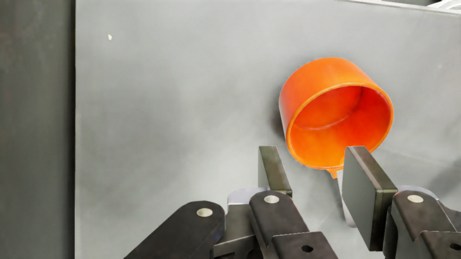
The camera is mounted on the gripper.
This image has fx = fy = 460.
Does the direction the gripper faces take it within 49 mm of the spot at pixel 126,126?

No.

nearest to the jaws — the spot at pixel 297,145 or the spot at pixel 130,144?

The spot at pixel 297,145.

How far ahead along the tool axis is the spot at pixel 126,126 from the TCP? In mm, please.

98 mm.

